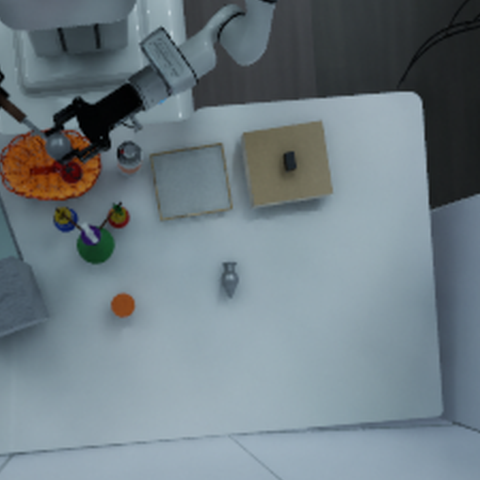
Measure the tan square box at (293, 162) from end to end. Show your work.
Physical size ≈ 14.7 cm
Edge pixels: (245, 170), (328, 157)
Size in the image = √((328 − 245)² + (170 − 157)²) = 84 px
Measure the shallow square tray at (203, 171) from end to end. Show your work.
Physical size ≈ 13.2 cm
Edge pixels: (155, 187), (228, 176)
Size in the image = √((228 − 155)² + (187 − 176)²) = 74 px
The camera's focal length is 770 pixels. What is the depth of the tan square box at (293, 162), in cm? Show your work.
Distance = focal length × physical size / size in the image = 770 × 14.7 / 84 = 134.8 cm
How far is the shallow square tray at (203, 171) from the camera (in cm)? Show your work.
Distance = focal length × physical size / size in the image = 770 × 13.2 / 74 = 137.4 cm
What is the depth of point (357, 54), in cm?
211.8
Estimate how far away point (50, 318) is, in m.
1.389
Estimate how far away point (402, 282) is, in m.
1.401
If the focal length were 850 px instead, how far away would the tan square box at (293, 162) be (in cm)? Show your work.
Distance = focal length × physical size / size in the image = 850 × 14.7 / 84 = 148.8 cm
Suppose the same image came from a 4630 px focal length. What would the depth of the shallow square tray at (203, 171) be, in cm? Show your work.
Distance = focal length × physical size / size in the image = 4630 × 13.2 / 74 = 825.9 cm
